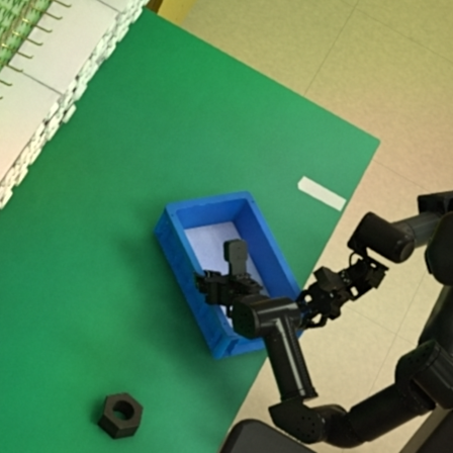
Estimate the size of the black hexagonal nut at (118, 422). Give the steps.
Physical size ≈ 10.7 cm
Edge pixels: (115, 439), (124, 392)
Apparent size = √((124 − 115)² + (439 − 392)²) = 48 px
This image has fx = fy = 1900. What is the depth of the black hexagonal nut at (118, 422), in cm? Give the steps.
Depth = focal length × physical size / apparent size = 1900 × 10.7 / 48 = 423.5 cm
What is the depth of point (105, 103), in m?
4.765
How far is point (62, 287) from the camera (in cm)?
438.7
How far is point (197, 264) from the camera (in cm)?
439.9
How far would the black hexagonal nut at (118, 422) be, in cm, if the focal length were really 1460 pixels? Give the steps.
Depth = focal length × physical size / apparent size = 1460 × 10.7 / 48 = 325.5 cm
